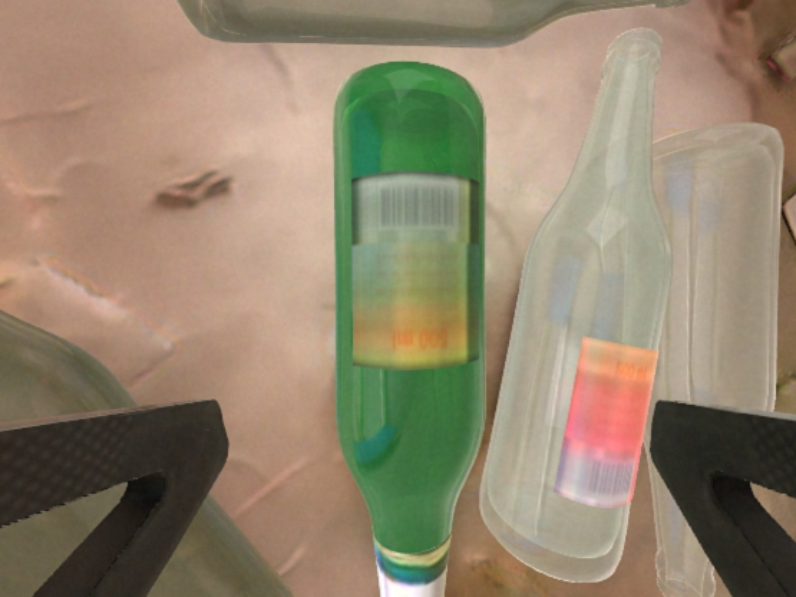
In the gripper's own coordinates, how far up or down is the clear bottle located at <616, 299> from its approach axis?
1.4 cm up
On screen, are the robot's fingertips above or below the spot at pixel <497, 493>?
above
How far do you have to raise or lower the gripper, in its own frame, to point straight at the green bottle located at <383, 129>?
8.0 cm up
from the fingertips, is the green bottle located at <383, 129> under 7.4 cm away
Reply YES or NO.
NO
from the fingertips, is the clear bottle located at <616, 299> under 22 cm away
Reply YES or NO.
YES
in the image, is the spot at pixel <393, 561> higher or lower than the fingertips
lower
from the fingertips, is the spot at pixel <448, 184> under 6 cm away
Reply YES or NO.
NO
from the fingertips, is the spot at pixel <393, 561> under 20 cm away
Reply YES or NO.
YES
